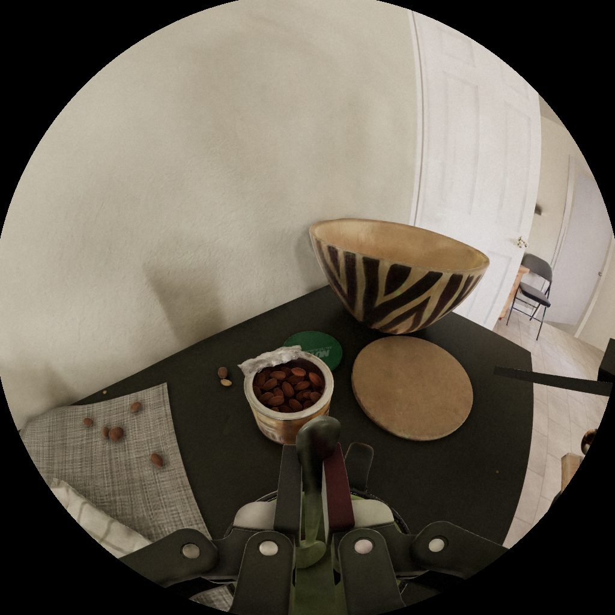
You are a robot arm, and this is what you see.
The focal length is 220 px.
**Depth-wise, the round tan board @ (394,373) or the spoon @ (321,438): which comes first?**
The closer one is the spoon.

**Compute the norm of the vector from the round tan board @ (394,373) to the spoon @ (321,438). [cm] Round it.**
I get 24cm.

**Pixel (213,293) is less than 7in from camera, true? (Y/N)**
N

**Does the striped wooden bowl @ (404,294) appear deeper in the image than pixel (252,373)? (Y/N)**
Y

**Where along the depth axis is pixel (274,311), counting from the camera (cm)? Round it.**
I'd say 41cm.

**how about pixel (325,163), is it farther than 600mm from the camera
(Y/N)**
N

